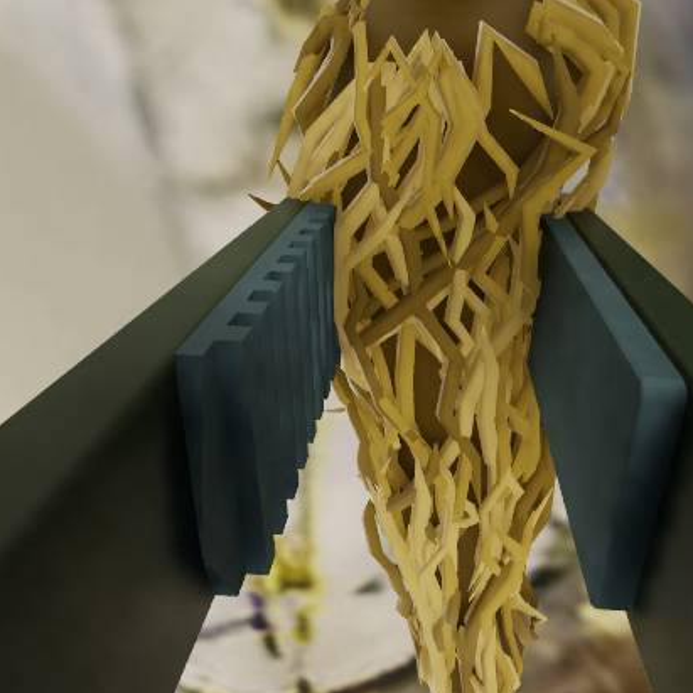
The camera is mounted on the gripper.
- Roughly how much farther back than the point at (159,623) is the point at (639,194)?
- around 33 millimetres
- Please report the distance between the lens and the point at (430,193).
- around 58 millimetres
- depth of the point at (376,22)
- around 54 millimetres
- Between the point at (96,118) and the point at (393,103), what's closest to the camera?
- the point at (393,103)
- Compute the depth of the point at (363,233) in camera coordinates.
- around 67 millimetres
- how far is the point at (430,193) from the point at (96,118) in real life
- around 61 millimetres
